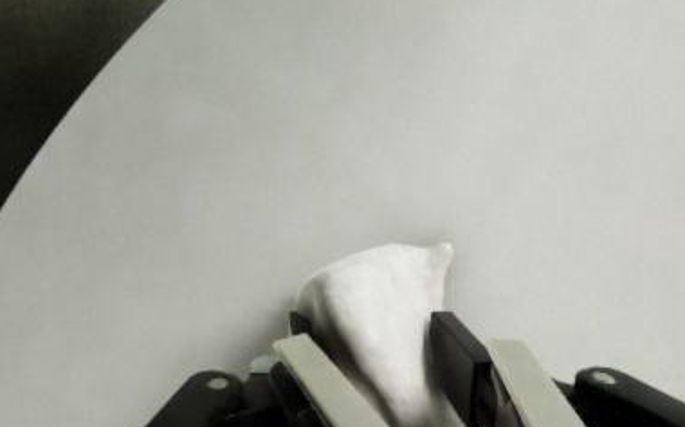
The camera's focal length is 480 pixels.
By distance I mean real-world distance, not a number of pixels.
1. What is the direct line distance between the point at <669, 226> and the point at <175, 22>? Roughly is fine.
20 centimetres.
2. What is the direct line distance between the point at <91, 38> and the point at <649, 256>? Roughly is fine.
124 centimetres.
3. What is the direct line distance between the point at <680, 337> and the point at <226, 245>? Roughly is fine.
19 centimetres.
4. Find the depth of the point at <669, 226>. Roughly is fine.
21 centimetres.
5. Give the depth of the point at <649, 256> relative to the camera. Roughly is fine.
21 centimetres.
